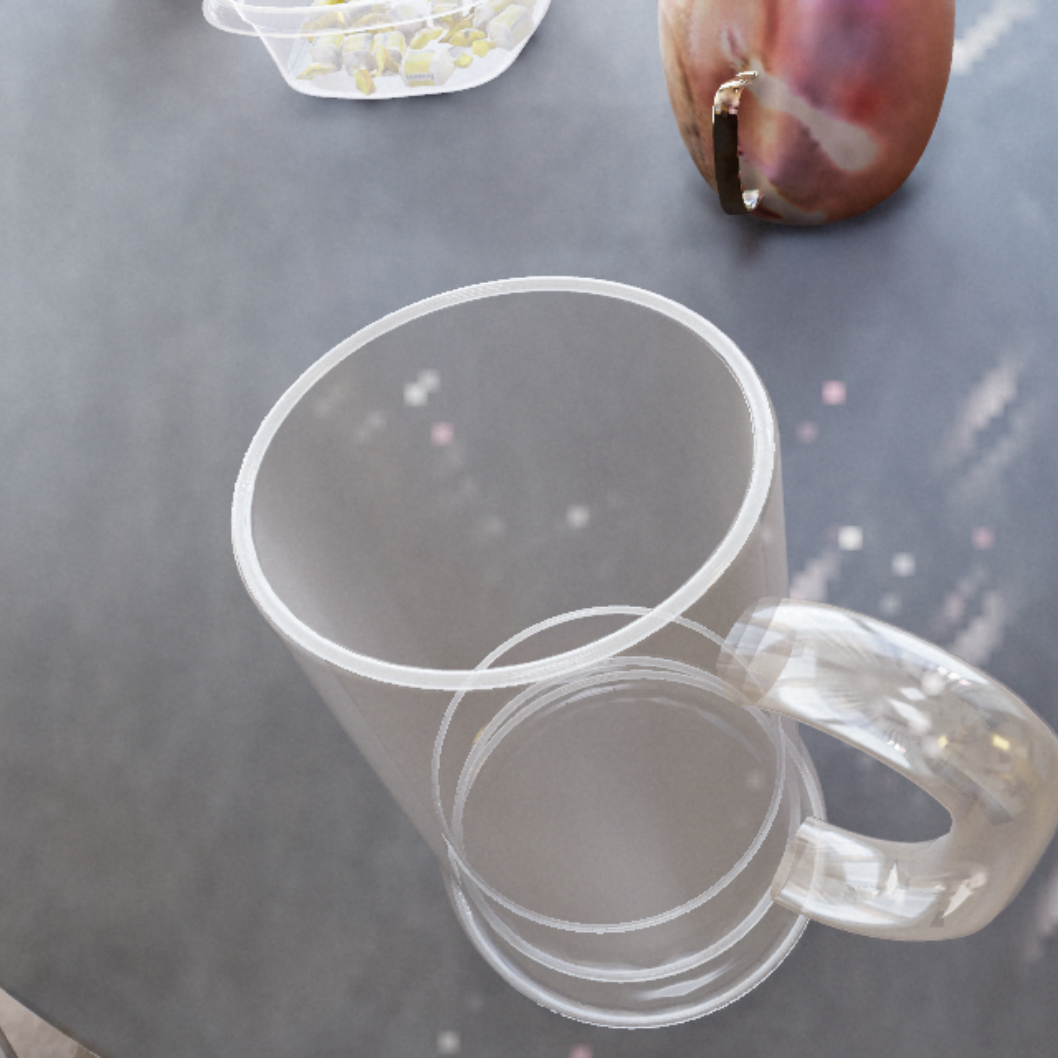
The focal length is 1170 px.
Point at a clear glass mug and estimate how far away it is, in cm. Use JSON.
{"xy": [551, 488], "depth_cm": 25.5}
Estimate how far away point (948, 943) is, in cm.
27.1
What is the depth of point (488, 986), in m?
0.287
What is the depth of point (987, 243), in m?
0.410
